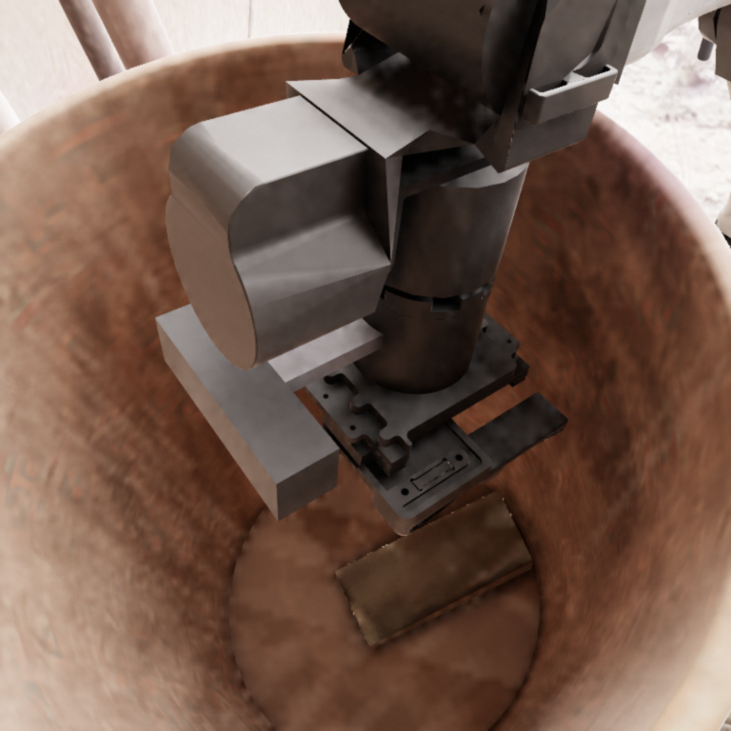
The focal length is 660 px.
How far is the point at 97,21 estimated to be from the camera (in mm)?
586

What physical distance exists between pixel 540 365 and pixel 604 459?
7.0 centimetres

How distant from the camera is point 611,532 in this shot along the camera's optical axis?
0.316 m

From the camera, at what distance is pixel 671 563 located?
0.696 ft

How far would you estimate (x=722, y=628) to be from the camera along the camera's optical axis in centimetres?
14.8

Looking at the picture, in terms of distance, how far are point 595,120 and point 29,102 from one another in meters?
1.177

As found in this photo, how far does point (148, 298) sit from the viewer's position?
0.383 m

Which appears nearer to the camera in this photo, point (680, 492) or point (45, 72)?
point (680, 492)

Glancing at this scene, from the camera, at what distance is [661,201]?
219mm

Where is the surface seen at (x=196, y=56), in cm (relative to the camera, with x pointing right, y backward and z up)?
(-7.6, -29.9, 14.0)

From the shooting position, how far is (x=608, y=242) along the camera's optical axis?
0.855ft

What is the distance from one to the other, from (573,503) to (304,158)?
29.7cm

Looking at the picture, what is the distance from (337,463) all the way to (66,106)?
20.3 cm

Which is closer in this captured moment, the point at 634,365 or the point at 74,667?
the point at 634,365

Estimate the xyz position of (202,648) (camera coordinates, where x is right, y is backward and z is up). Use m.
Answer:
(-0.120, -0.485, -0.208)

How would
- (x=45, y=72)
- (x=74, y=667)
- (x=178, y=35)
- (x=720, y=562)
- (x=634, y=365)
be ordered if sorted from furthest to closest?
(x=178, y=35) → (x=45, y=72) → (x=74, y=667) → (x=634, y=365) → (x=720, y=562)

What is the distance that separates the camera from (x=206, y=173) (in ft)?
0.572
